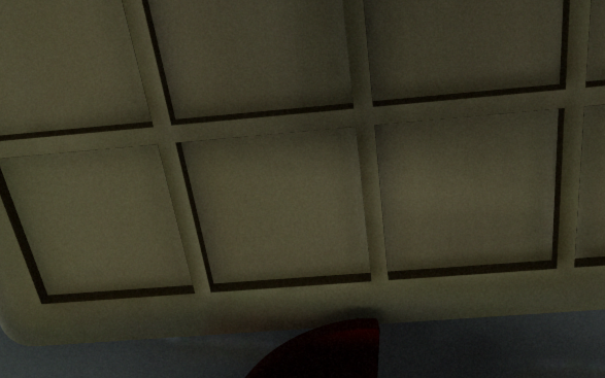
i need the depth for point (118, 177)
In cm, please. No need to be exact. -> roughly 10 centimetres
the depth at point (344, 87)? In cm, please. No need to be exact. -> roughly 9 centimetres
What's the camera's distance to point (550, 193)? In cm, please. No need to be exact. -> roughly 10 centimetres
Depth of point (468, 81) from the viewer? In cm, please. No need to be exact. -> roughly 9 centimetres
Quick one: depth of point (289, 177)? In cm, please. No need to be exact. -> roughly 10 centimetres
